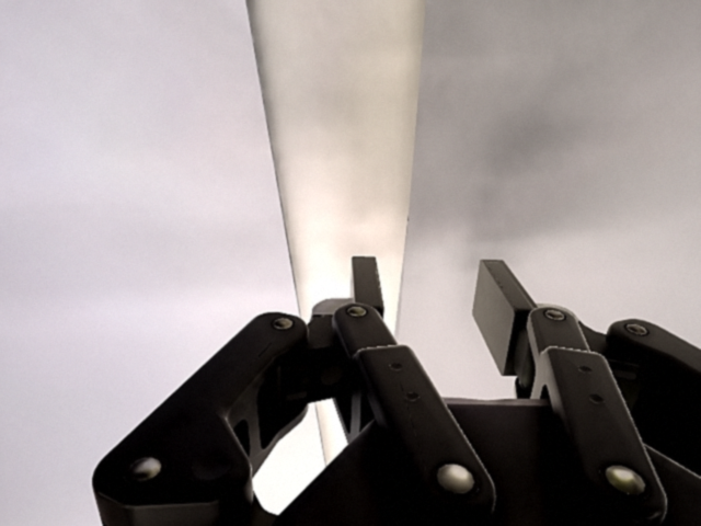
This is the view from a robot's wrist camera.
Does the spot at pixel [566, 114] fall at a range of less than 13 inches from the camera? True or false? True.
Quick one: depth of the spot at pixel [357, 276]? 6.0 inches.
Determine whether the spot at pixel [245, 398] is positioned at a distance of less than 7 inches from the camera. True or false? True.
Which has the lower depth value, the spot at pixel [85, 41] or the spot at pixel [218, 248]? The spot at pixel [85, 41].
